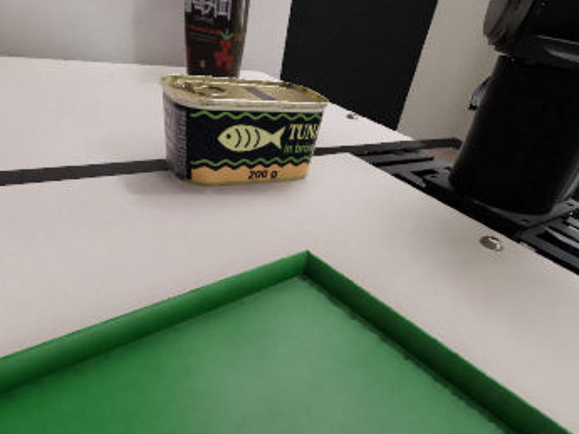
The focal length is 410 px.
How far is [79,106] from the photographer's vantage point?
0.340 m

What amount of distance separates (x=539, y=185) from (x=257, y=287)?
206mm

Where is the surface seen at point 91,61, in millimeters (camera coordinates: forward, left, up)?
(498, 232, 176)

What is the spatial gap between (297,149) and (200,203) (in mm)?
75

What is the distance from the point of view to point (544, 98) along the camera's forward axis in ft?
0.820

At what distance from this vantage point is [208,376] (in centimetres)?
11.7

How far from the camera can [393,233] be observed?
0.770ft

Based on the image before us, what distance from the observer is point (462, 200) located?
0.287 meters

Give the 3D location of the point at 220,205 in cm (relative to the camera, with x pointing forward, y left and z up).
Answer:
(22.8, 3.9, 0.4)

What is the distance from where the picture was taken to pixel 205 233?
0.198 meters

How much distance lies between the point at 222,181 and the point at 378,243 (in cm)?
9.7

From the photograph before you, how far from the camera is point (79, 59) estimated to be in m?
0.490

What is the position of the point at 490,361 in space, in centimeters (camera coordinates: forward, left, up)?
(15.2, -7.6, -5.6)

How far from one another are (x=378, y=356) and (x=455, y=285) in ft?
0.252

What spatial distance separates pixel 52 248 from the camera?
16.5 cm

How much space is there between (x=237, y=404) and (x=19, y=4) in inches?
19.51

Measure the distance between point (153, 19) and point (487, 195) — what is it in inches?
17.23

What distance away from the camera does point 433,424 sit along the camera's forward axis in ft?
0.382
